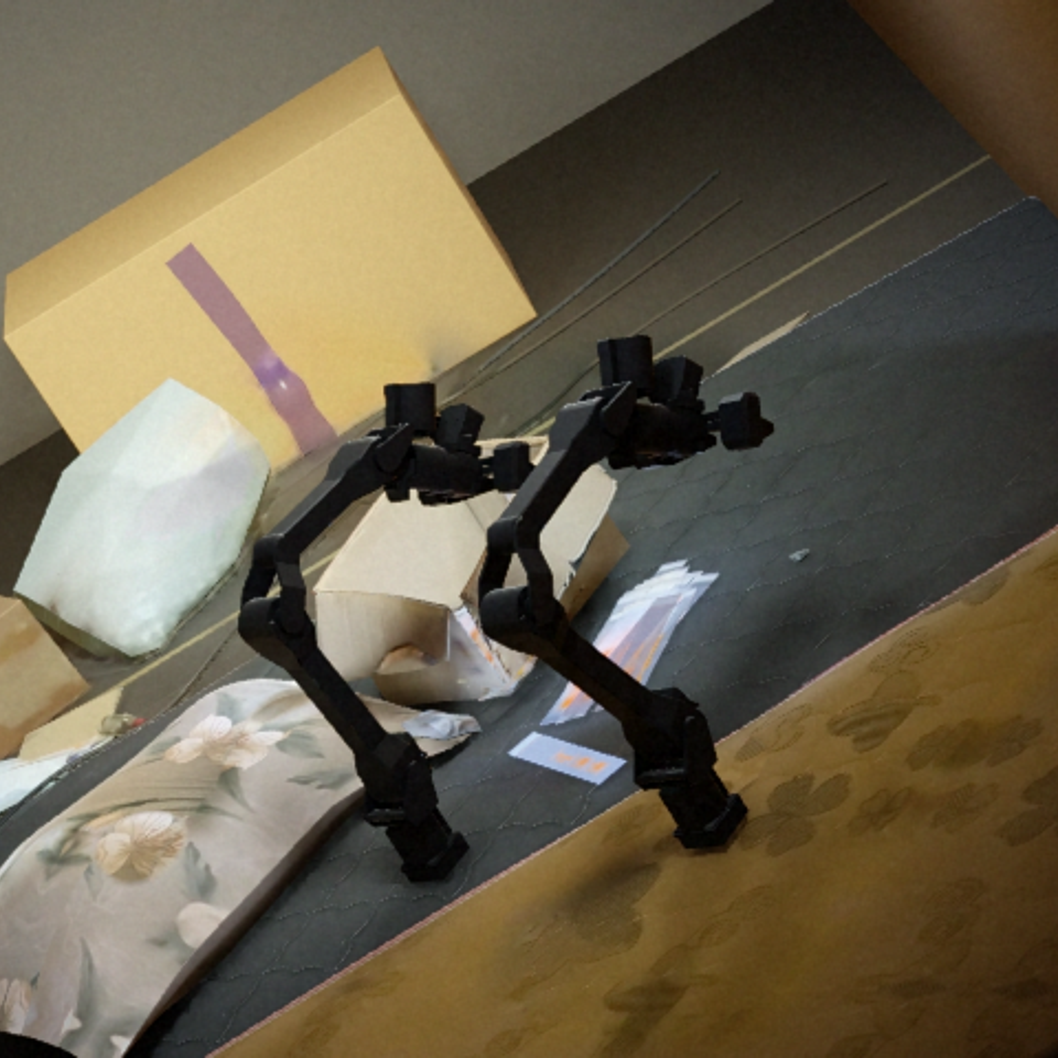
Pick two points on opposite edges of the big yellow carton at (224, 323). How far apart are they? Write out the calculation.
Actual size ≈ 80.2 cm
Edge pixels: (61, 424), (460, 179)
Size in the image = √((460 - 61)² + (424 - 179)²) = 468 px
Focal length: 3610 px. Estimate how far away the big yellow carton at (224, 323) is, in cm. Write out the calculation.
Distance = focal length · actual size / size in the image = 3610 · 80.2 / 468 = 618.6 cm
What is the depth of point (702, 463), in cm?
507.3
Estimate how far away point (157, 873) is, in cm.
452.2
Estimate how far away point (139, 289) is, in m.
6.134
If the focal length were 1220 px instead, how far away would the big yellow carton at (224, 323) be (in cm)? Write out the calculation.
Distance = focal length · actual size / size in the image = 1220 · 80.2 / 468 = 209.1 cm
